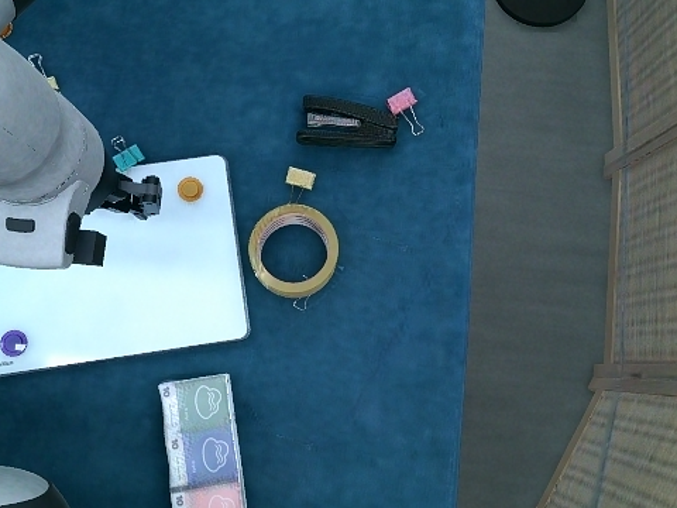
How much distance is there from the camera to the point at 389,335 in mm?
758

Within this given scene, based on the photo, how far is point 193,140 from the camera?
2.563 feet

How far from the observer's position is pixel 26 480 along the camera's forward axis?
0.341 meters

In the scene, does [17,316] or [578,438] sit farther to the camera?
[578,438]

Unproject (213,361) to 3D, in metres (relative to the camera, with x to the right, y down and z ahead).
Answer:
(-0.143, 0.123, 0.742)

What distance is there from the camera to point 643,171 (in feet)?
4.613

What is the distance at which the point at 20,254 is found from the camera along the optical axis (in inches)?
18.71

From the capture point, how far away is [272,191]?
0.777 m

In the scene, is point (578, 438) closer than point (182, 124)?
No

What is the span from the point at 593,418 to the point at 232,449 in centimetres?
99.2

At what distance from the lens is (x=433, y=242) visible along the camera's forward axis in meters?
0.779

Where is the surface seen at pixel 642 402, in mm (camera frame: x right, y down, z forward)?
(580, 284, 1262)

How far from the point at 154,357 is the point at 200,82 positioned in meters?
0.335

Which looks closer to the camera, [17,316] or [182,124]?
[17,316]

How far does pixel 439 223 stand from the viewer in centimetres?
78.3

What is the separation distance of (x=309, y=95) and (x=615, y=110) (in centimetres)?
104.6

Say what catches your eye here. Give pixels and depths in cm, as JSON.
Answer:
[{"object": "yellow tape roll", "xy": [288, 216], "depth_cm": 73.3}, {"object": "yellow binder clip", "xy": [301, 178], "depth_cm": 77.2}, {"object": "black stapler", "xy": [377, 136], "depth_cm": 76.6}, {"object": "pink binder clip", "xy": [395, 100], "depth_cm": 79.0}, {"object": "teal binder clip", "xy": [130, 161], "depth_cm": 76.0}]

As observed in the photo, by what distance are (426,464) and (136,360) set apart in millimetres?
350
